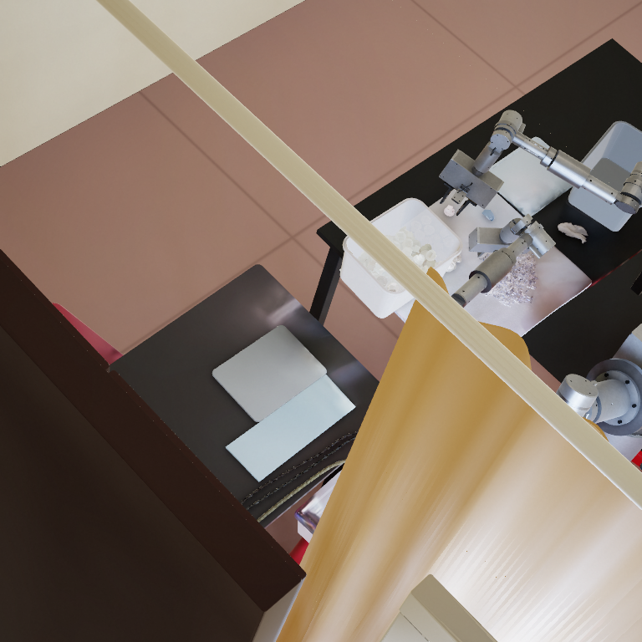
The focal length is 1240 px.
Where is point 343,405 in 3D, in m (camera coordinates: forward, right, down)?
(3.017, 0.054, 0.206)

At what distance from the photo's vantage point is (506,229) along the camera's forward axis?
9.844 ft

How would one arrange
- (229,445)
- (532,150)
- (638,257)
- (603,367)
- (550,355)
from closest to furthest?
(603,367), (229,445), (532,150), (550,355), (638,257)

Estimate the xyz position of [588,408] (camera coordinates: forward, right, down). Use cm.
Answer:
(250.3, 53.7, 17.6)

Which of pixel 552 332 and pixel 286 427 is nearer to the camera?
pixel 286 427

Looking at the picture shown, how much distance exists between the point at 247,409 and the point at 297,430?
0.13m

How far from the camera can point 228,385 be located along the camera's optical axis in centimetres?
298.8

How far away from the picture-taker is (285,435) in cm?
294.4

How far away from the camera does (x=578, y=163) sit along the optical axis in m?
3.12

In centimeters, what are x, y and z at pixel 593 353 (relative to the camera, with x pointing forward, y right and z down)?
(414.8, 90.7, 10.7)

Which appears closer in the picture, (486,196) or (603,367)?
(603,367)

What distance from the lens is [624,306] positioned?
14.046 ft

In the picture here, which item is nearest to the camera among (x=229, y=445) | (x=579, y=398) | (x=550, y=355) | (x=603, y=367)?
(x=579, y=398)

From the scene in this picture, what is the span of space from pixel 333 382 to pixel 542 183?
3.095 ft

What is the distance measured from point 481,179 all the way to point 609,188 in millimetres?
326

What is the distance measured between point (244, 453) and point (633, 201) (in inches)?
45.52

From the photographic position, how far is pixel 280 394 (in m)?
3.00

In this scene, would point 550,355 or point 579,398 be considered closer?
point 579,398

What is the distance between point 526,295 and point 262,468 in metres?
0.89

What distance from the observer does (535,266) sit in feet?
10.97

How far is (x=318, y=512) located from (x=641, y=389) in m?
0.95

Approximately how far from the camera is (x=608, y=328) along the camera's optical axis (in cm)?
421.5

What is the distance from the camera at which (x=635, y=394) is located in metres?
2.63
